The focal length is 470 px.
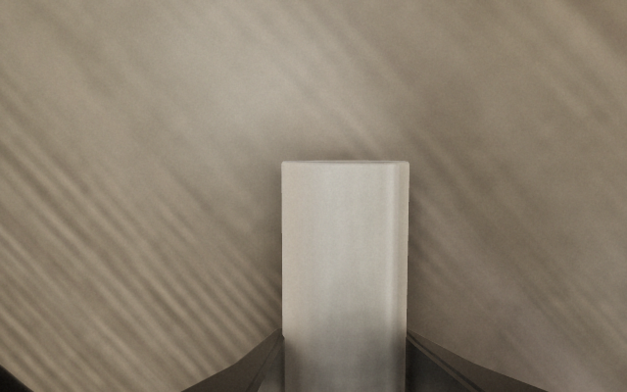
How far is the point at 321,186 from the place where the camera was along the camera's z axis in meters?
0.10

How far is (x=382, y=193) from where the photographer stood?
9.7 centimetres

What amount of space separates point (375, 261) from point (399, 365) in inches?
1.01

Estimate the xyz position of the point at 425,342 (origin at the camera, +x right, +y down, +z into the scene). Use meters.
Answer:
(0.024, 0.031, 0.100)

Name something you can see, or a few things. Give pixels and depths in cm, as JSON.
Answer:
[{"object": "tall wooden cylinder", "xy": [325, 278], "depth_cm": 9.7}]

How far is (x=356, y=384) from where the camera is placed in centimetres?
9.9

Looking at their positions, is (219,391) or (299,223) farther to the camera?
(299,223)

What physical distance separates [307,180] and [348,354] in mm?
37

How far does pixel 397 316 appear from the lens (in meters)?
0.10

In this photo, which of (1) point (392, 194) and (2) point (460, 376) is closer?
(2) point (460, 376)

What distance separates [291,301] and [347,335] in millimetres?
14

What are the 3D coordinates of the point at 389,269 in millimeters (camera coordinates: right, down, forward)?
(16, 15, 99)

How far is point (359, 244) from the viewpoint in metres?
0.10

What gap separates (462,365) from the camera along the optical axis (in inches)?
3.20

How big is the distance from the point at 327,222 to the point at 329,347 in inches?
1.03

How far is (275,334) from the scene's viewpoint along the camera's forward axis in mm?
109

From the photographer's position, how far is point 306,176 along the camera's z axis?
0.320ft
